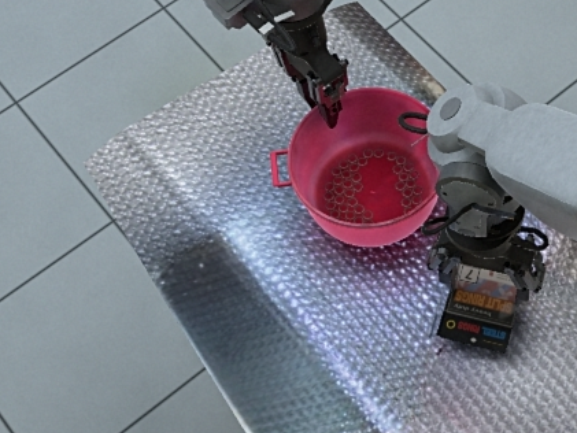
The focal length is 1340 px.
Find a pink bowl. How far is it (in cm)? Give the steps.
Location: (326, 147)
Edges: (315, 220), (425, 105)
Size in pixels = sqrt((425 - 315)^2 + (220 - 105)^2) = 159 px
Real size ≈ 16.7 cm
Depth = focal length * real size / size in pixels = 1340 * 16.7 / 159 = 140.7 cm
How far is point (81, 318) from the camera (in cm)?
215.6
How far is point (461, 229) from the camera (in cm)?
115.1
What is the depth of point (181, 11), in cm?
250.4
